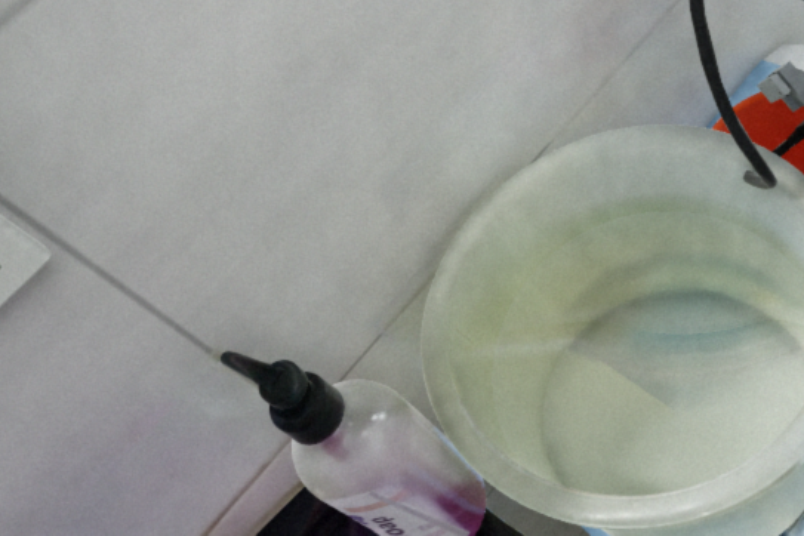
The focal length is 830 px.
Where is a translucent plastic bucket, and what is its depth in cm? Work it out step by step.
Location: (554, 369)
Edges: (579, 525), (711, 128)
Span in the image = √((711 - 579)² + (525 - 128)²) = 418 px
Physical span ≈ 24.2 cm
Depth = focal length × physical span / span in the image = 830 × 24.2 / 418 = 48.1 cm
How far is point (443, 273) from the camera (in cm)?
51.4
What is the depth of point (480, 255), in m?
0.531
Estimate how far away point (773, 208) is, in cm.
49.8
